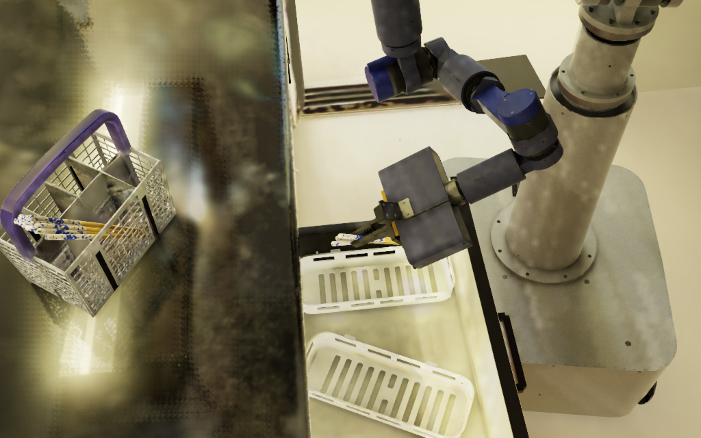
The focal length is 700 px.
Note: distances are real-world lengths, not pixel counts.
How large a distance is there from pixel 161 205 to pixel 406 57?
0.450 metres

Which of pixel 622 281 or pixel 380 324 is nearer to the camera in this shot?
pixel 380 324

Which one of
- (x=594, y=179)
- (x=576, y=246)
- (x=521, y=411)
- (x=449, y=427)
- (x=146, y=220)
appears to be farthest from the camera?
(x=576, y=246)

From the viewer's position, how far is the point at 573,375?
1.546 metres

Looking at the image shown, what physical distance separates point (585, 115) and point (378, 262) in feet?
1.519

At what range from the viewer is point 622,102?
126.6cm

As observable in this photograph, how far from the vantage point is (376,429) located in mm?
1103

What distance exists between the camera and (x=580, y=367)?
1.514m

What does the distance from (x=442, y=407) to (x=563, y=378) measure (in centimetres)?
55.5

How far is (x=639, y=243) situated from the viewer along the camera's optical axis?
1.697 meters

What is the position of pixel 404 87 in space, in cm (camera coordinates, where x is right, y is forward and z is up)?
(9.1, 118.8, 22.1)

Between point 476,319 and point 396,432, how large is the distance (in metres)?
0.217

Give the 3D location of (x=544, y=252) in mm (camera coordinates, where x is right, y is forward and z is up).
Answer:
(440, 1597, -77)

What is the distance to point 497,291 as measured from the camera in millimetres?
1628

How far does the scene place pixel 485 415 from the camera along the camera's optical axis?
109.1cm

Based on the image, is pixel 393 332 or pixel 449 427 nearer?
pixel 449 427

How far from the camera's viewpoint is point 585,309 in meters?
1.593
